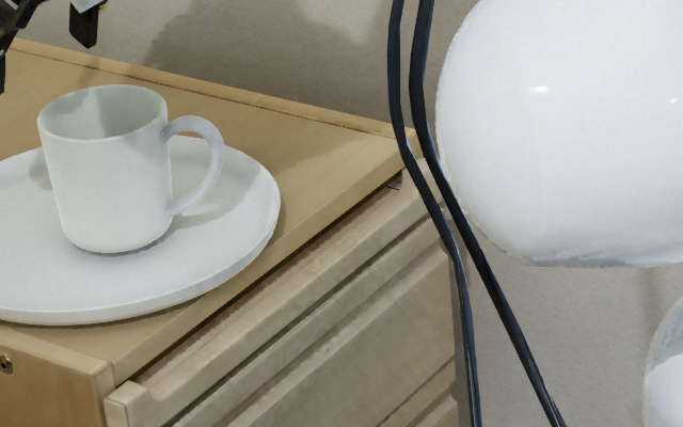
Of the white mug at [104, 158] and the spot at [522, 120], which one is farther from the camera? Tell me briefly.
The more distant is the white mug at [104, 158].

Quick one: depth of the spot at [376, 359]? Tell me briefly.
The camera is 1.61 meters from the spot at [376, 359].

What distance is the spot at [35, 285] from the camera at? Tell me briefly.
Looks like 1.46 meters.

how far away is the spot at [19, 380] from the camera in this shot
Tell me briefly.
Approximately 1.41 meters.

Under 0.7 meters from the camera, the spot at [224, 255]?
no

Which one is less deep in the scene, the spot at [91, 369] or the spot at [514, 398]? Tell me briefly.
Closer: the spot at [91, 369]

